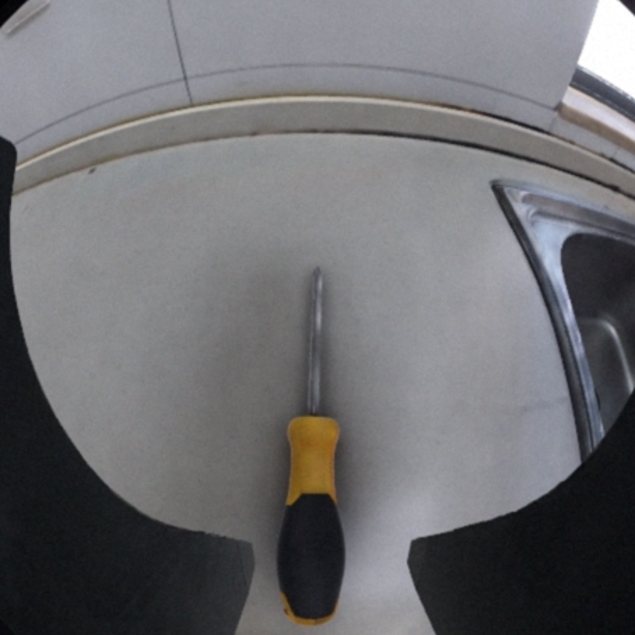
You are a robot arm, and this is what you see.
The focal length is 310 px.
Judging by eye, point (379, 410) is 168 mm from the camera.
The photo places point (106, 94) at a depth of 247 mm.
The actual distance between point (104, 249) and point (106, 94) is close to 219 mm.
Taking depth into account, point (379, 410) and point (269, 509) are 83 mm apart.
